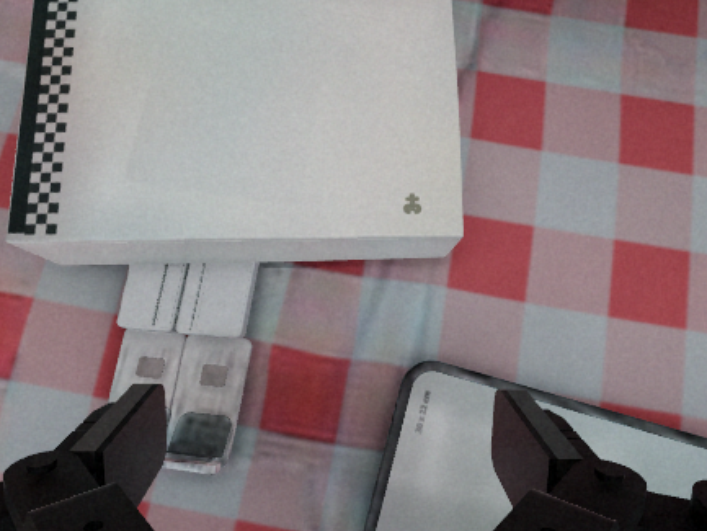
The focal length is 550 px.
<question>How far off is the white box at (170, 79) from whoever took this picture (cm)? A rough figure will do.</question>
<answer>23 centimeters</answer>
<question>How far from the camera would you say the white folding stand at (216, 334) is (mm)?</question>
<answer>260 millimeters</answer>
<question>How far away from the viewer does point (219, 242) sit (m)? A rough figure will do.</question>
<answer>0.23 meters</answer>
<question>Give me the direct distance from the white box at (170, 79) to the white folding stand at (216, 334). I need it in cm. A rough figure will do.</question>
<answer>12 centimeters</answer>
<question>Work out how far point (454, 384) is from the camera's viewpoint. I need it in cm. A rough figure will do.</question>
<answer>27 centimeters</answer>
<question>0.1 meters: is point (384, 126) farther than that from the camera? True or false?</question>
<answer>true</answer>
